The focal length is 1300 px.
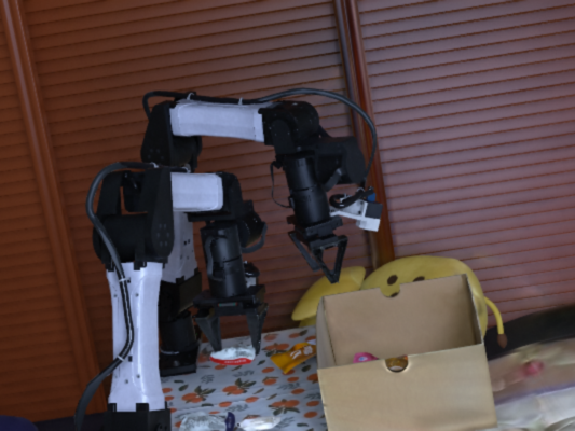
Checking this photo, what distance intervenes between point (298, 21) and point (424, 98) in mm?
303

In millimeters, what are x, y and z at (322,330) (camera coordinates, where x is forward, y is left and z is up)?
(2063, -55, -182)

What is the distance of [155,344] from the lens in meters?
1.728

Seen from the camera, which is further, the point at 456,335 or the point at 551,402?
the point at 551,402

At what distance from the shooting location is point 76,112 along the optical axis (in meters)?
2.725

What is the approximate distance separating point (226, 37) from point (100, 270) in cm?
57.4

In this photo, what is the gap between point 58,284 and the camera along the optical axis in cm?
277.2

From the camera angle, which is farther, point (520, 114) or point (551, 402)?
point (520, 114)

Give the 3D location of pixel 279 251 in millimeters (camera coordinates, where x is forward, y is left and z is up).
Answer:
(2786, 16, -77)

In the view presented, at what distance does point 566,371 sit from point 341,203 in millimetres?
737

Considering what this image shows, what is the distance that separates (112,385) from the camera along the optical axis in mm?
1707

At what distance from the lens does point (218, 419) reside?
2.000 metres

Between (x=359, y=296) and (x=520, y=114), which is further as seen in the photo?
(x=520, y=114)

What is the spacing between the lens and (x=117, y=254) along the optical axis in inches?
66.96

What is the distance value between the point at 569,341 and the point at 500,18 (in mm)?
660

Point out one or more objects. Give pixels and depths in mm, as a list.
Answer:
- snack pack [299,349]: 2204 mm

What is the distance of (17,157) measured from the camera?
271.9 centimetres

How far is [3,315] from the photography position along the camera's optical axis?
2808mm
